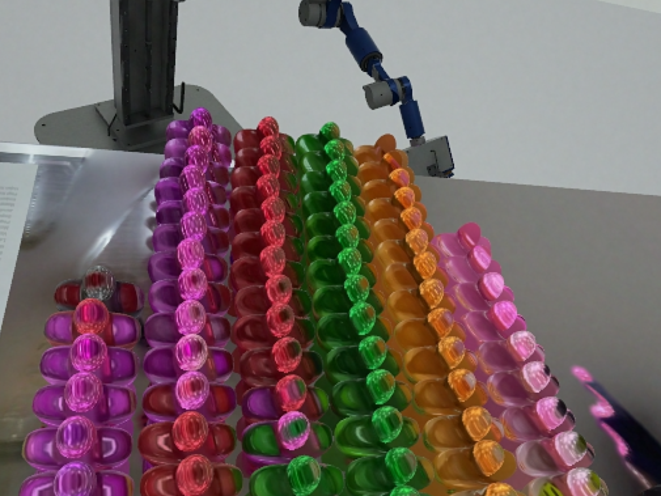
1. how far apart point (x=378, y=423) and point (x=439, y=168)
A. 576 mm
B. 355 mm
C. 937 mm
C.
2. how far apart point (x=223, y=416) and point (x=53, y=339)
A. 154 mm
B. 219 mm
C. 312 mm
A.
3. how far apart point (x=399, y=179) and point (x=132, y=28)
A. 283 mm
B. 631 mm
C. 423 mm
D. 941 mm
D.
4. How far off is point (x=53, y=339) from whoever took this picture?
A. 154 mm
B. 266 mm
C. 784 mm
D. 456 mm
D.
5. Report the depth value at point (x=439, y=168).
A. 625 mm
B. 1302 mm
B.
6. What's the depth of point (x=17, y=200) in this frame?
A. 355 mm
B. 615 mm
B.
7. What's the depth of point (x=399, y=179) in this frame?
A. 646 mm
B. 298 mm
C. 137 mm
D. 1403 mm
A.
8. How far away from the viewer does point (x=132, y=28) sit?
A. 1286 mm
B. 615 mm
A.
